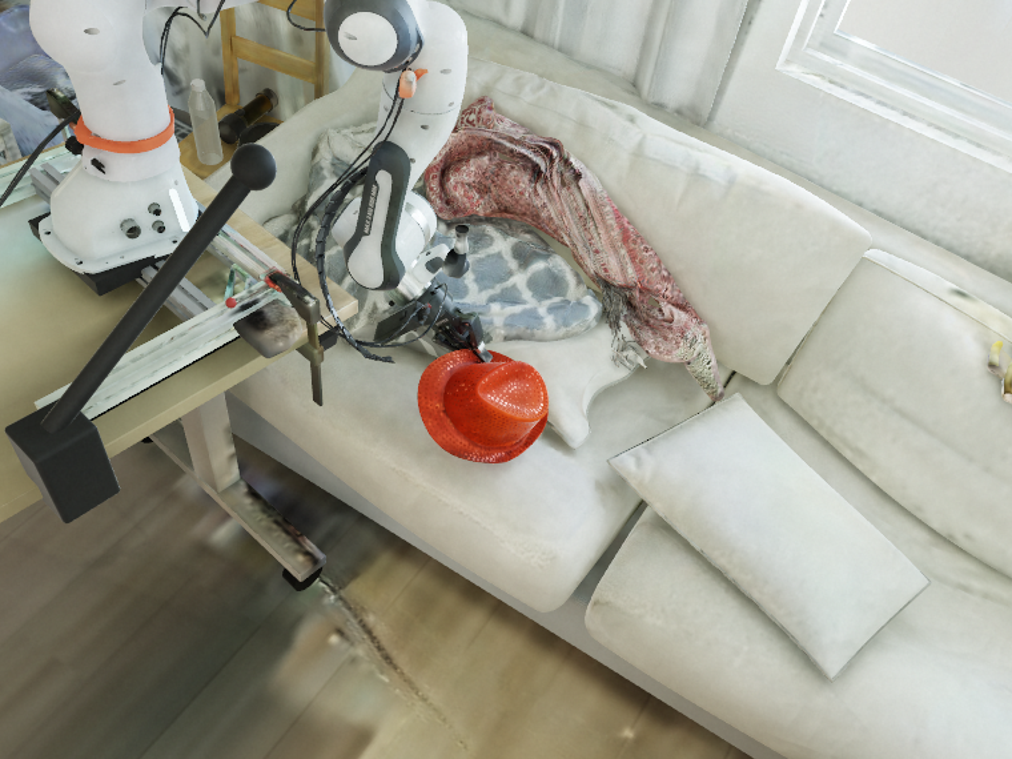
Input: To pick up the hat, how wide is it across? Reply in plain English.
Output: 0.23 m
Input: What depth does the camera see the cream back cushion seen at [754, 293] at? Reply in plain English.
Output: Depth: 1.72 m.
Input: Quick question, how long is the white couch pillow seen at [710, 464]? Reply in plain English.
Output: I make the white couch pillow seen at [710, 464] about 0.52 m.
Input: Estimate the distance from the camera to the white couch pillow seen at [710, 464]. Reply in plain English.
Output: The depth is 1.61 m.
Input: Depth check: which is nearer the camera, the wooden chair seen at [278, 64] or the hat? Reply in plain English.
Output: The hat is closer to the camera.
